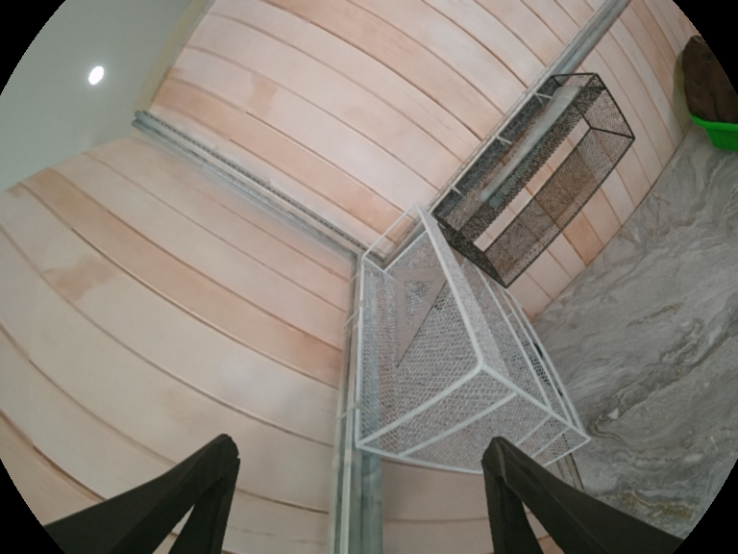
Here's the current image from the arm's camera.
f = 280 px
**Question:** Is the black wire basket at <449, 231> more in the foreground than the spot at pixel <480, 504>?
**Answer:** no

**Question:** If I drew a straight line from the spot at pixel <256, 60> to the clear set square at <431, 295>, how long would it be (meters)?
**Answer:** Roughly 0.455 m.

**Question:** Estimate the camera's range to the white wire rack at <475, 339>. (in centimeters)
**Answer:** 16.3 cm or so.

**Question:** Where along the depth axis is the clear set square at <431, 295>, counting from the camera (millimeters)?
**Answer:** It's about 302 mm away.

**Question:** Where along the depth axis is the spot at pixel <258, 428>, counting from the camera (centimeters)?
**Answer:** I'd say 20.1 cm.

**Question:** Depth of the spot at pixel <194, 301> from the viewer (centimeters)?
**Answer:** It's about 24.7 cm away.

